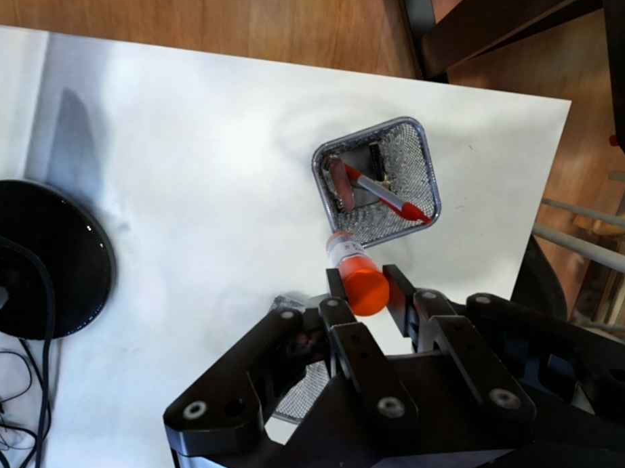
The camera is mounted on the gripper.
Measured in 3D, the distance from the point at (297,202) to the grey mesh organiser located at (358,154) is 9.2 centimetres.
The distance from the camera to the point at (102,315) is 40.7 centimetres.
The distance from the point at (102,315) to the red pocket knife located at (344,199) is 35.0 centimetres.
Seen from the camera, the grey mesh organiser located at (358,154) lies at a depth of 36.7 centimetres.
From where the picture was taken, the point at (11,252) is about 36.2 centimetres away.
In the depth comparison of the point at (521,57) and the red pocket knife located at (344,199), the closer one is the red pocket knife located at (344,199).
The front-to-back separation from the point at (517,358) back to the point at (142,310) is 29.4 centimetres.
